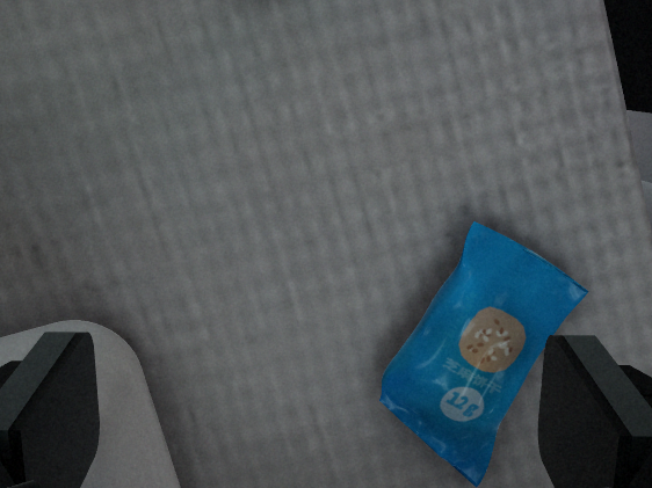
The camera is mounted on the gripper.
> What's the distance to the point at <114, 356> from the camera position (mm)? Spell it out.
three hundred thirty-five millimetres
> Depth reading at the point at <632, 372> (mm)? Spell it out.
one hundred forty-two millimetres
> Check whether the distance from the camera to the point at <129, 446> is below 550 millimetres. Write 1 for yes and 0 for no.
1
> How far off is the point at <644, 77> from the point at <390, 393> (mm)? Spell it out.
two hundred ninety-five millimetres
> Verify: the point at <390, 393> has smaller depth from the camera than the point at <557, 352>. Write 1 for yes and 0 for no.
0
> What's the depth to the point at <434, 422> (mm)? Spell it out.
three hundred seventy-four millimetres
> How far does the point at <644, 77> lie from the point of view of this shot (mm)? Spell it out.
five hundred sixty millimetres
